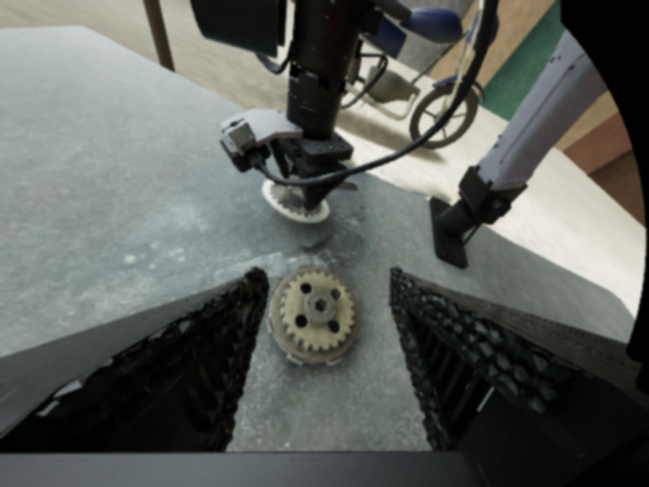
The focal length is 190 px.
Question: Would you say the round metal clutch component at column 283, row 337 is left or right of the gripper? Format: JSON
Answer: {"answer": "left"}

Question: Please state the horizontal and vertical adjustment that aligns the gripper's axis with the clutch hub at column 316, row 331. In inches, please. Format: JSON Positive means right and down.
Answer: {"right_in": 0, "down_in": 5}

Question: What's the end-effector-frame vertical offset between the gripper's line and the round metal clutch component at column 283, row 337 (inches)? Format: JSON Use signs: + is down.
Answer: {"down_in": 5}

Question: Before grasping, in my camera's picture, do I need to go up or down to point straight at the spot at pixel column 124, row 156? Format: JSON
Answer: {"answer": "up"}

Question: Distance the end effector must still advance to come level with the round metal clutch component at column 283, row 337 (inches)? Format: JSON
Answer: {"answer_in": 2}

Question: What side-to-side motion aligns the claw with the spot at pixel column 209, row 274 (inches)? Format: JSON Positive means right.
Answer: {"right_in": -5}

